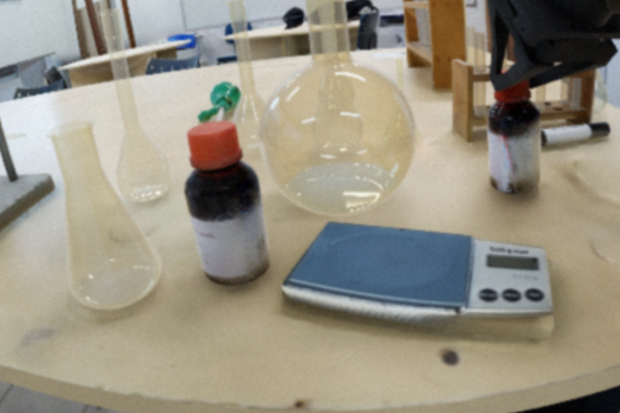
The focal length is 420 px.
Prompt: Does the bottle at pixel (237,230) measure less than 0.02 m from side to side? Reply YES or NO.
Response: NO.

